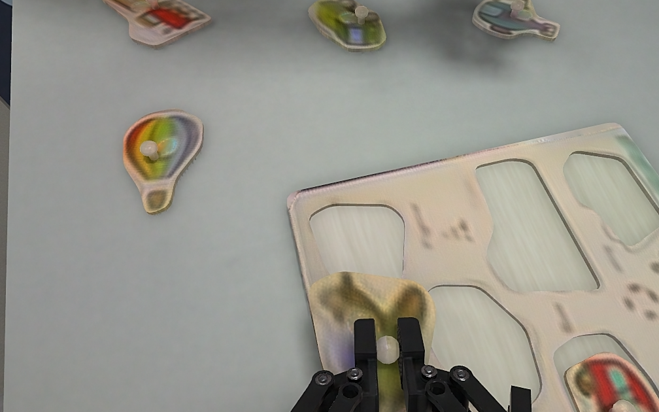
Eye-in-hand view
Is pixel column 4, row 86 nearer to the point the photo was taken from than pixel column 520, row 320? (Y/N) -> N
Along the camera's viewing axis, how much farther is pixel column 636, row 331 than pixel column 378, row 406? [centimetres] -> Roughly 6.9 cm
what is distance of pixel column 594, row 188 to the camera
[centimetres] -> Roughly 25.8 cm
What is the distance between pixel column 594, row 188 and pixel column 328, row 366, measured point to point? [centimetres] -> Roughly 19.0 cm
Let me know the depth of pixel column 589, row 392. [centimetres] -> Roughly 20.4 cm
